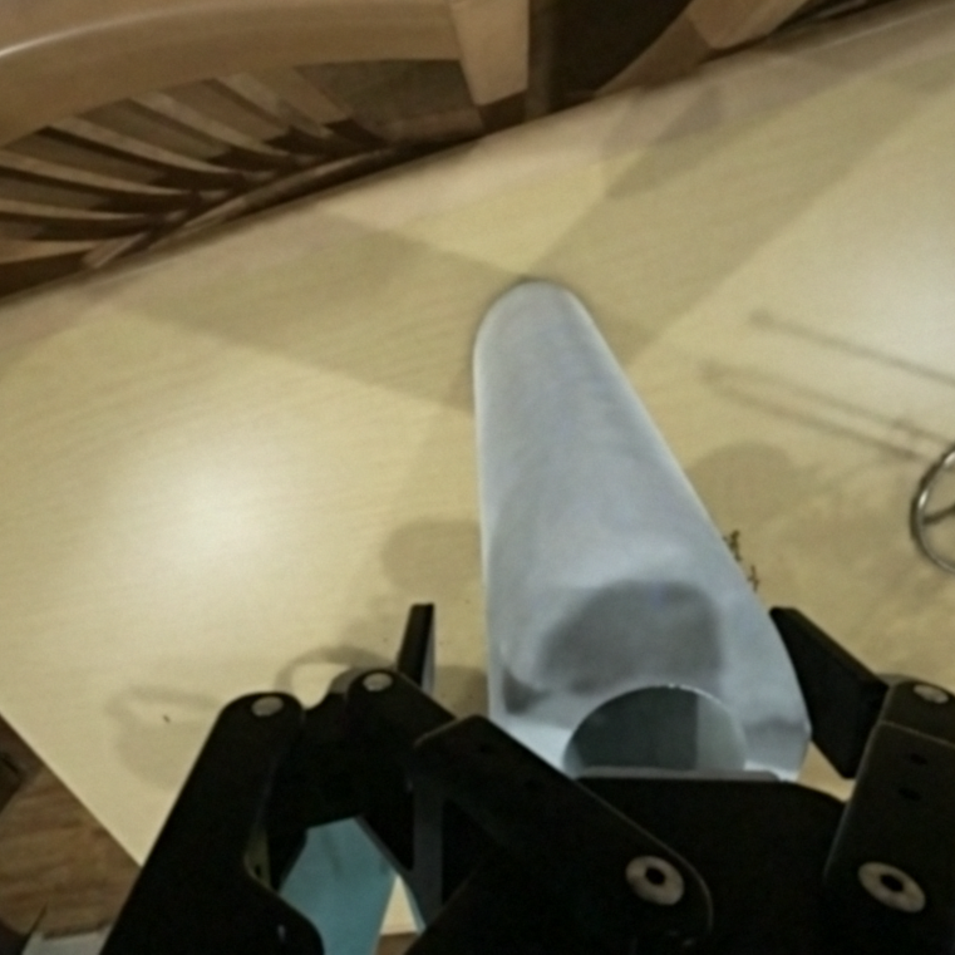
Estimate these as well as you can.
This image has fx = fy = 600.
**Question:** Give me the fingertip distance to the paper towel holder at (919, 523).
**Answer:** about 36.5 cm

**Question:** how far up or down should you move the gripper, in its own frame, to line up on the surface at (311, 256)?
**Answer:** up 12.3 cm

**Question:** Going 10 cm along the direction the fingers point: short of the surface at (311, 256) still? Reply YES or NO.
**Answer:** YES

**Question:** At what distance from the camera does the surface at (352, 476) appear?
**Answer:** about 41.6 cm

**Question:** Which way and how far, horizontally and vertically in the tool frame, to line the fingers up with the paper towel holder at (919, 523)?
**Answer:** right 27.1 cm, down 4.7 cm

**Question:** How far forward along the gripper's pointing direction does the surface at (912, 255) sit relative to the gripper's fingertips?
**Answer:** about 20.1 cm

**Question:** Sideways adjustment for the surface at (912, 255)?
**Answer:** right 21.2 cm

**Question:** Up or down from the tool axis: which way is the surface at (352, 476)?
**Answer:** down

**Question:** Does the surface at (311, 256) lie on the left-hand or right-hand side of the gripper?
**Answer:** left

